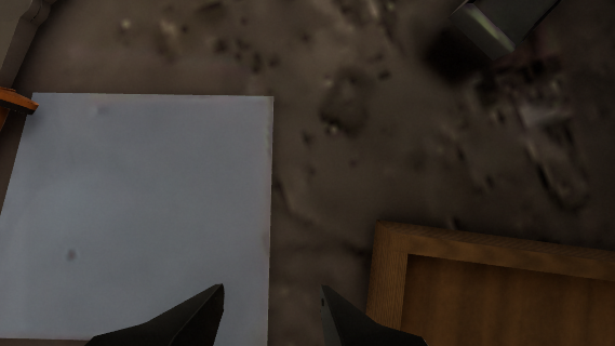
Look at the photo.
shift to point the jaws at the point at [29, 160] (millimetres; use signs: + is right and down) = (-132, -34)
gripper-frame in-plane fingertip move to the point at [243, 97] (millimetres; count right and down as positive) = (-21, -67)
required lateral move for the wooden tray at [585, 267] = right
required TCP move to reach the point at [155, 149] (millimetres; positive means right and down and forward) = (-67, -39, +74)
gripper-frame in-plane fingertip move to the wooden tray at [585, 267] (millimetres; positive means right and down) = (+133, +12)
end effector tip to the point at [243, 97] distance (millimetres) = 102
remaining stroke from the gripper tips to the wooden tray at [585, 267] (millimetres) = 52
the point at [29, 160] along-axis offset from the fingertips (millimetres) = 73
